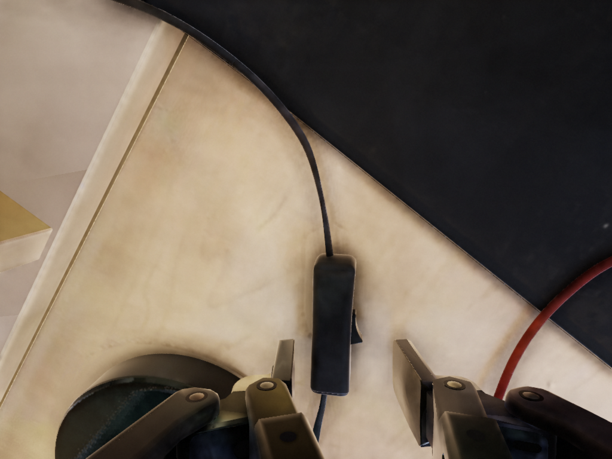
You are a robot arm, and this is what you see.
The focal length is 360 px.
1. Identify whether point (162, 182) is left or right of the gripper in the image.
Options: left | right
left
2. Is point (177, 388) sitting left or right of the fingertips?
Options: right | left
left
3. In the camera's picture, would you move the gripper up or down to point at point (177, 388)?
Options: up | down
down
4. How far in front of the tool tip does point (162, 182) sit along the gripper's axis, ignoring sideways offset? [centimetres]
1.2 cm.
